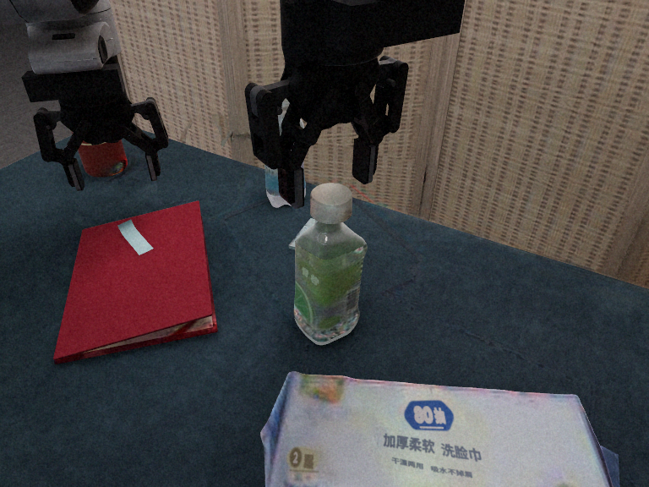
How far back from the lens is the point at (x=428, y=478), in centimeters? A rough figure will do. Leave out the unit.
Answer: 29
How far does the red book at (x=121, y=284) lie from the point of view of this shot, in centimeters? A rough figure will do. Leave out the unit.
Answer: 55
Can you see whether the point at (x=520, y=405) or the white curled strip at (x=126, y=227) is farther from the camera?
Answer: white curled strip at (x=126, y=227)
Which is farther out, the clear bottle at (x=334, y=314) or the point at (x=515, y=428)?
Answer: clear bottle at (x=334, y=314)
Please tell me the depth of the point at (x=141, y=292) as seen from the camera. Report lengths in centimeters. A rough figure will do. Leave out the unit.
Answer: 53
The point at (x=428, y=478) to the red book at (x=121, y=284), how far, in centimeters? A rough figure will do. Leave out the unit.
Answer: 40
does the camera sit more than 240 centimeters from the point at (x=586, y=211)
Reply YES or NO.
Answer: NO
